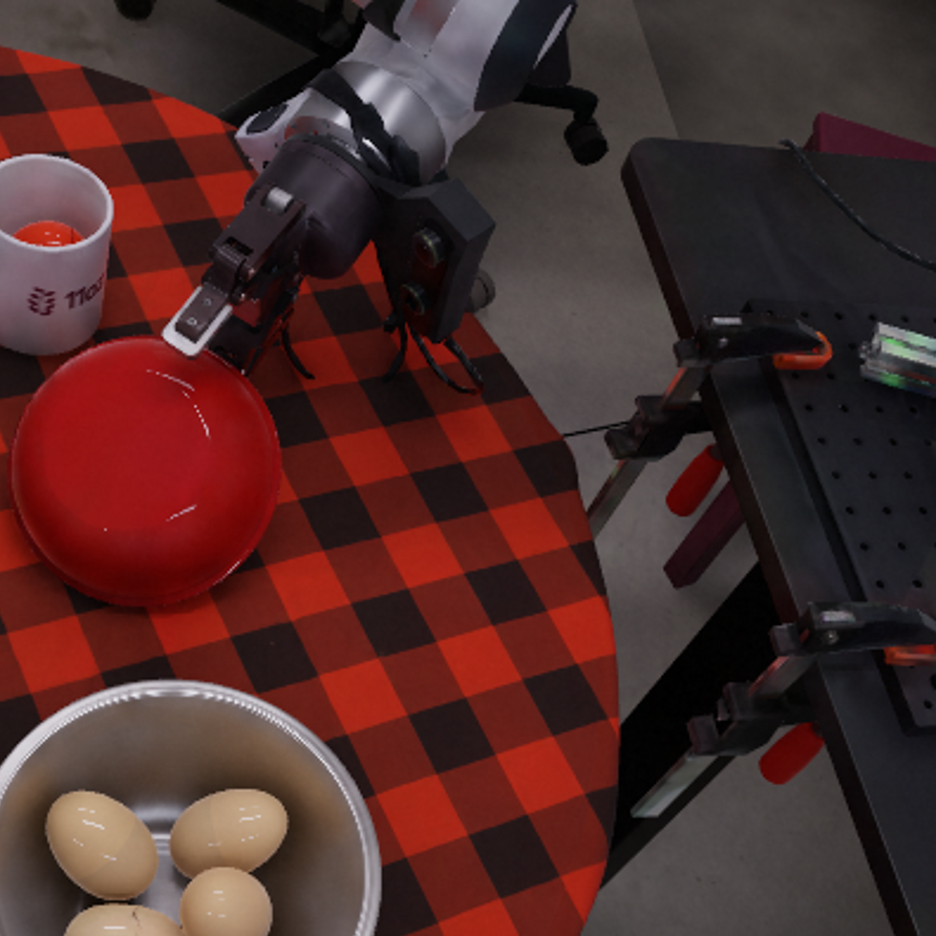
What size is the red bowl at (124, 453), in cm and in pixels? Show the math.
Physical size ≈ 15.9 cm
Opposite edges: (47, 567), (241, 373)
Size in the image = √((241 - 47)² + (567 - 373)²) = 274 px
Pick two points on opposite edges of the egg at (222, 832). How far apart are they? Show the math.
Physical size ≈ 6.2 cm
Opposite edges: (168, 839), (286, 824)
Size in the image = √((286 - 168)² + (839 - 824)²) = 119 px
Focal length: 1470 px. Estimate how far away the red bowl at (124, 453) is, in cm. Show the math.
Distance from the camera = focal length · physical size / size in the image = 1470 · 15.9 / 274 = 85.3 cm
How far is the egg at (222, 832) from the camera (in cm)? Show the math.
Distance from the camera = focal length · physical size / size in the image = 1470 · 6.2 / 119 = 76.6 cm
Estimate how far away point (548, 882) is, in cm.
84.0
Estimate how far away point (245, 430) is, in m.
0.838
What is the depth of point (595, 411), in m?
2.074
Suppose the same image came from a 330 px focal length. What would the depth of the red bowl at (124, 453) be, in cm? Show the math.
Distance from the camera = focal length · physical size / size in the image = 330 · 15.9 / 274 = 19.1 cm
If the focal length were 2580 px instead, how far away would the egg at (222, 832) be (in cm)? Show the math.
Distance from the camera = focal length · physical size / size in the image = 2580 · 6.2 / 119 = 134.4 cm
